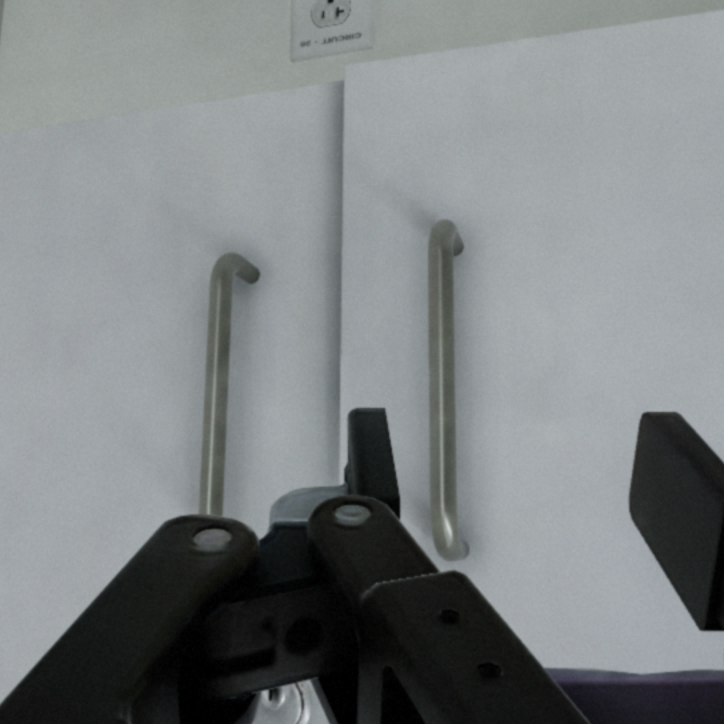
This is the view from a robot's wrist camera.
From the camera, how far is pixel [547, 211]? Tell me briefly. Around 30.3 cm.
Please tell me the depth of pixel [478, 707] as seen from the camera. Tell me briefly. I'd say 8.1 cm.
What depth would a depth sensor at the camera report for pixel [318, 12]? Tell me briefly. The camera is 73.9 cm from pixel [318, 12].
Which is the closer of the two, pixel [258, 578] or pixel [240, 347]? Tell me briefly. Pixel [258, 578] is closer to the camera.
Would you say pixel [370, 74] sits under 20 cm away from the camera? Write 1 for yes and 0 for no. 0
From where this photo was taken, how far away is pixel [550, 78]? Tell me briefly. Maybe 31.2 cm.
